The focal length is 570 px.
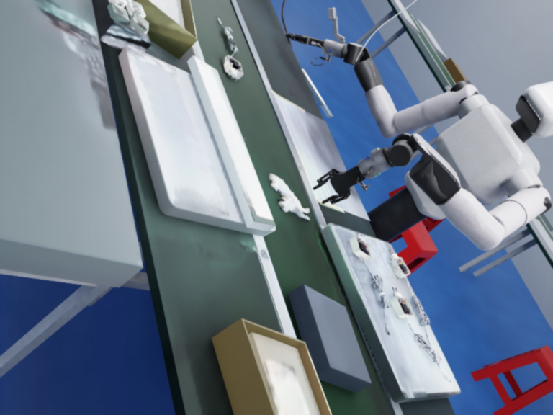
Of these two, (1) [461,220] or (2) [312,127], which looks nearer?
(1) [461,220]

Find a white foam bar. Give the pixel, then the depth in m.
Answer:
(240, 181), 1.328 m

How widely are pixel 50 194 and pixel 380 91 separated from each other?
1468 mm

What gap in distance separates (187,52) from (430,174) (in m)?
0.772

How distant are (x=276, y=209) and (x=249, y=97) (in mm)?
460

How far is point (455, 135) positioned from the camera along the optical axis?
1848 millimetres

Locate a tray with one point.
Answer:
[188, 136]

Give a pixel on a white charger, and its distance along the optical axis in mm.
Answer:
(400, 305), 1608 mm

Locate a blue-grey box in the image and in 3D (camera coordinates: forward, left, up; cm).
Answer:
(334, 357), at (123.4, -12.6, -32.5)

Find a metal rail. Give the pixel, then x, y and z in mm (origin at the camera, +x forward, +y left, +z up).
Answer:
(316,213), at (1679, -118, -18)

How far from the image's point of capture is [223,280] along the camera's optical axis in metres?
1.178

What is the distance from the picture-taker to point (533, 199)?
1652mm

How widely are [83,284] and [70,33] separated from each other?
571mm

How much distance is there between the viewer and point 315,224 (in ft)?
5.413

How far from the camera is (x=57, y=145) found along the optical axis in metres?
1.013

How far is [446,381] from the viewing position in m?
1.602

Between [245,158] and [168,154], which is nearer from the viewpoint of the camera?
[168,154]

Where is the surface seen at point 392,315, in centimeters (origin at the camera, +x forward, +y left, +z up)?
(158.1, -32.2, -30.2)

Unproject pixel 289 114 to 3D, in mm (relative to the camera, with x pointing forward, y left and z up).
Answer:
(1963, -44, 322)

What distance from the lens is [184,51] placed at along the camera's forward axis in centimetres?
156.9

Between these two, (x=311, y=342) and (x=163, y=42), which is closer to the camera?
(x=311, y=342)

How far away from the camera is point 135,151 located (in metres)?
1.204
